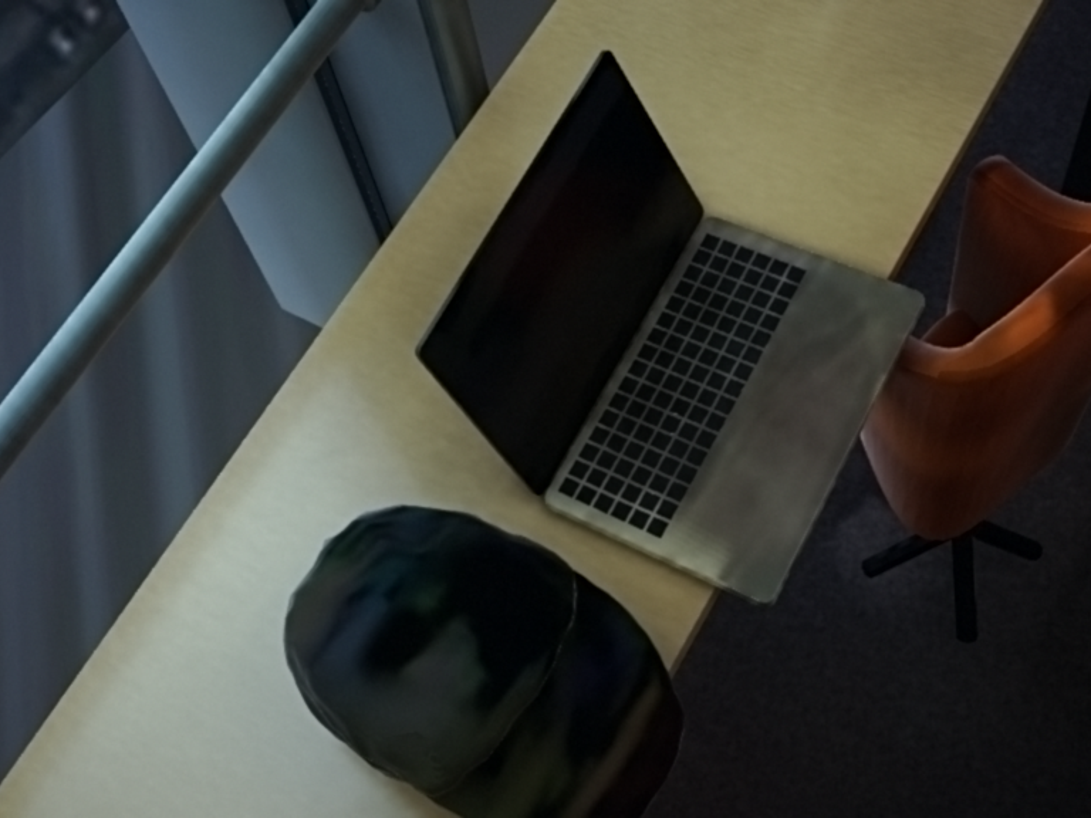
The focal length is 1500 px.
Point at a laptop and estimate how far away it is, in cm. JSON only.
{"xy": [797, 367], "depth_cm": 135.6}
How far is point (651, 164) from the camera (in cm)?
138.1
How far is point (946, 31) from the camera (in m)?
1.521
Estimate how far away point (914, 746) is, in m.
1.930
